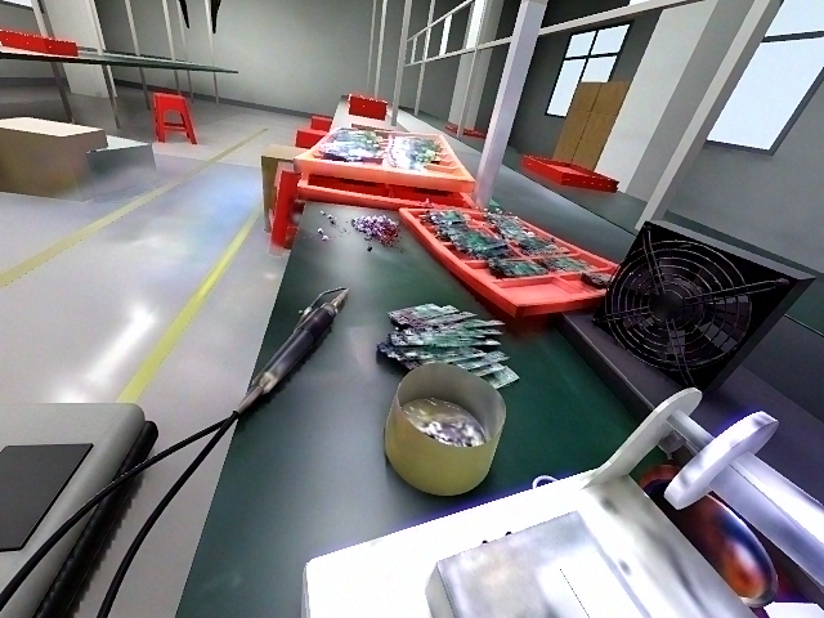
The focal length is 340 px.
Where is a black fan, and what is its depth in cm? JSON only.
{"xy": [697, 278], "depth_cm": 32.4}
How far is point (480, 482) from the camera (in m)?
0.242
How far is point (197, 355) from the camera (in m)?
1.262
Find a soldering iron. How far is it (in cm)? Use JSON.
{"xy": [313, 327], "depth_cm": 32.1}
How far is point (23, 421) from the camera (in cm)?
74.3
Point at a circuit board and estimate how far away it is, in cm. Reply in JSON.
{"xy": [434, 310], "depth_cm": 41.1}
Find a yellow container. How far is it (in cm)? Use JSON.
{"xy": [428, 465], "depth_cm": 21.5}
